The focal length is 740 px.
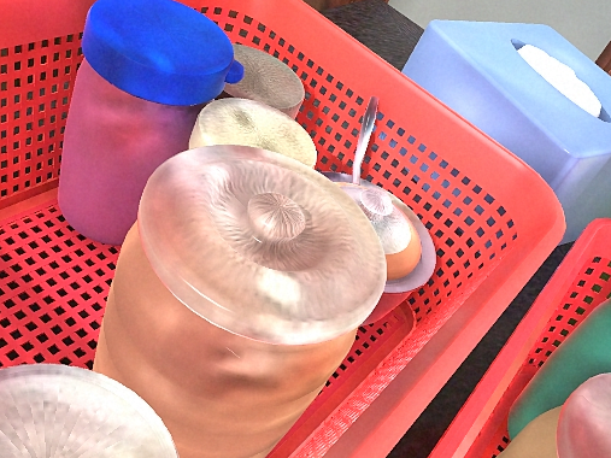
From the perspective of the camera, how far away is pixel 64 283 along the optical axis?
317 millimetres

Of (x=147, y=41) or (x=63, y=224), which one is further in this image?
(x=63, y=224)

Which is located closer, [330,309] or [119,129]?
[330,309]

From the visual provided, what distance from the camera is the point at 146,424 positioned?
0.221 m

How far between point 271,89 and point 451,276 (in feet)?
0.414

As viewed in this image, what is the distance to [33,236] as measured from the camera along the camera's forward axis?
0.328m

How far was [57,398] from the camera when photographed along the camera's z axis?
0.708 ft

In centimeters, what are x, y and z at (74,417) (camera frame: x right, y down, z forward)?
(-6.6, 5.4, 21.3)

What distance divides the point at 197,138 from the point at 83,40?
0.060 meters

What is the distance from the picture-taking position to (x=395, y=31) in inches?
25.72

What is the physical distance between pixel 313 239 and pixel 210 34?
118 mm

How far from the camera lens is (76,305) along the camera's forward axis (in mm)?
315

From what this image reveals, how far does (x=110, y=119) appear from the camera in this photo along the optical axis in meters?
0.291

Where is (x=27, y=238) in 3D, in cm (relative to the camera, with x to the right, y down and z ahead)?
(-12.3, 0.4, 32.7)

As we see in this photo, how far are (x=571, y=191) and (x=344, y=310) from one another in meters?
0.265

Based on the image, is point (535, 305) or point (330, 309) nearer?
point (330, 309)

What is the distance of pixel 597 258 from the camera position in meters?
0.505
